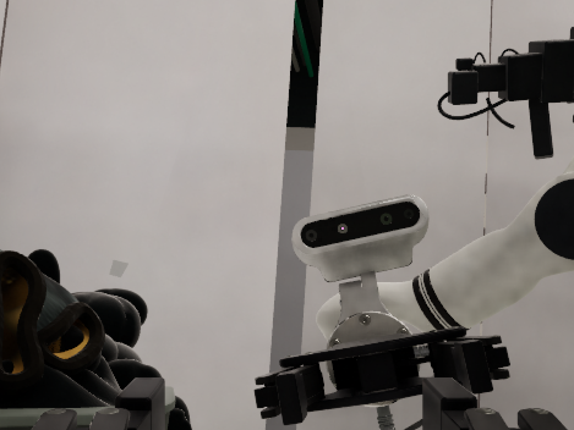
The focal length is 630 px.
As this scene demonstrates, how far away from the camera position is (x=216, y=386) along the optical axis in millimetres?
830

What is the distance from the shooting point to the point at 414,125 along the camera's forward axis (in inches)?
59.78

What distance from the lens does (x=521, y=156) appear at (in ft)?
4.915

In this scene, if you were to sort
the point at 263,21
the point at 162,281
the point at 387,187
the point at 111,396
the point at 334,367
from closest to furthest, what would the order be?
the point at 111,396 < the point at 334,367 < the point at 162,281 < the point at 263,21 < the point at 387,187

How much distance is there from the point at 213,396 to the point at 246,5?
547 mm

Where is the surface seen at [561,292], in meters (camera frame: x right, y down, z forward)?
(0.627, 0.178, 1.452)

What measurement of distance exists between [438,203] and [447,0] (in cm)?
50.5

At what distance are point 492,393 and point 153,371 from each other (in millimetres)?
1278

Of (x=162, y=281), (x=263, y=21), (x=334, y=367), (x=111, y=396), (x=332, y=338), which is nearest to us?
(x=111, y=396)

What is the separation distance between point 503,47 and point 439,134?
0.879 ft

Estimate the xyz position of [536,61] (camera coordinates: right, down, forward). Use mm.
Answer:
(262, -161, 671)

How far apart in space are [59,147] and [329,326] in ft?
1.669

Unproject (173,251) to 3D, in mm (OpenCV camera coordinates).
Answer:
(-154, 49, 850)

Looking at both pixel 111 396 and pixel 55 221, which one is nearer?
pixel 111 396

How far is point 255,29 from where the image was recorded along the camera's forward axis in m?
0.900

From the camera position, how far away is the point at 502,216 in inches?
58.19

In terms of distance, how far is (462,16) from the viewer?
1.552 meters

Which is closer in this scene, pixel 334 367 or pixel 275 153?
pixel 334 367

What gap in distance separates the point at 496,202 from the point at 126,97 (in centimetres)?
94.4

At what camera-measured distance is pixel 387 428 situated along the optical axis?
1.313 ft

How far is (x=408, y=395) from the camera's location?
281 mm

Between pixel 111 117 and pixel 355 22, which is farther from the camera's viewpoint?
pixel 355 22

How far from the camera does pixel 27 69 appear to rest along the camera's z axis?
0.879 meters
